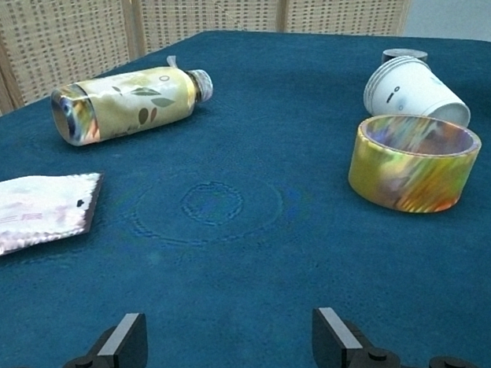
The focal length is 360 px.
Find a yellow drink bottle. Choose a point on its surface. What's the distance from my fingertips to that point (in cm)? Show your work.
Where the fingertips would meet: pixel (229, 332), depth ≈ 15.1 cm
Yellow drink bottle: pixel (120, 113), depth ≈ 39.6 cm
Forward = object depth - fingertip depth = 39.6 - 15.1 = 24.5 cm
Right of the fingertips ≈ -11.3 cm
Down from the fingertips ≈ -16.7 cm
Straight-line distance = √(forward² + right² + down²) = √(24.5² + (-11.3)² + (-16.7)²) = 31.7 cm
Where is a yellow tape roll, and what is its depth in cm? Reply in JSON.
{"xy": [411, 181], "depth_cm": 27.3}
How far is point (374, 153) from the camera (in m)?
0.282
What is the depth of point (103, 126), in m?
0.392
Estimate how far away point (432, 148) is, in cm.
32.8
